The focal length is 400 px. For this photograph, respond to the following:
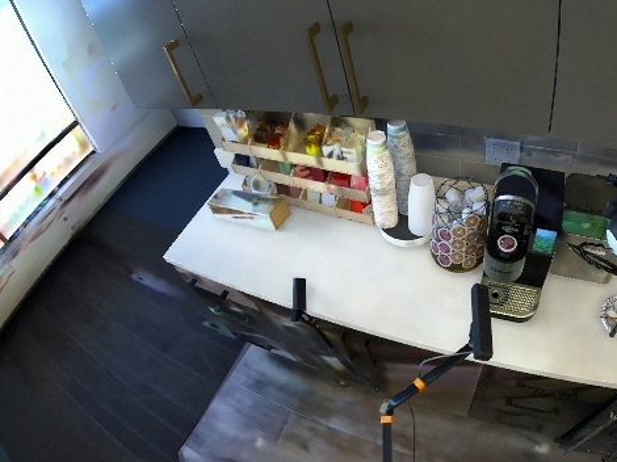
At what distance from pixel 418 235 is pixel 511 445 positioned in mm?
1154

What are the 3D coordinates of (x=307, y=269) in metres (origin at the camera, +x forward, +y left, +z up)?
(1.443, 0.003, -0.141)

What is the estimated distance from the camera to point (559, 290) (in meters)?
1.091

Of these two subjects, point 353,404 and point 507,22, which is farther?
point 353,404

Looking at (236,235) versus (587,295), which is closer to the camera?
(587,295)

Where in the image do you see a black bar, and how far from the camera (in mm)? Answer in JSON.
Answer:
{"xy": [299, 294], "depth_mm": 1257}

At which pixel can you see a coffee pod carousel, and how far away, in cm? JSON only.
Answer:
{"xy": [468, 240], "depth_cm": 113.5}

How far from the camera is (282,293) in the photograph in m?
1.402

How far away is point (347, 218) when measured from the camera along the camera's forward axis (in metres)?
1.549

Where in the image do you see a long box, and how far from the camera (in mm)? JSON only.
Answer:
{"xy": [243, 202], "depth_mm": 1685}

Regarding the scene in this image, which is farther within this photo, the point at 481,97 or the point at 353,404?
the point at 353,404

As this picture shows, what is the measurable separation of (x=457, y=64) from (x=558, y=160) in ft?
2.166

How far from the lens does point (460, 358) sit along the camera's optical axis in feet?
2.573

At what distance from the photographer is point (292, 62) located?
0.905 metres

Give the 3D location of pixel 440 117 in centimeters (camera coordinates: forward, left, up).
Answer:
(83.0, -29.7, 25.3)

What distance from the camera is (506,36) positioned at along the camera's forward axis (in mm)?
610

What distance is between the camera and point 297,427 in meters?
1.884

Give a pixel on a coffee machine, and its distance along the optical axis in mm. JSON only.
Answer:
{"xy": [519, 213], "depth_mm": 867}

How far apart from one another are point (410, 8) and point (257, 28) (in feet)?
1.264

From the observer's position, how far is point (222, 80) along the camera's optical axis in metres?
1.065

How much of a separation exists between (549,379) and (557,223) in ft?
1.619
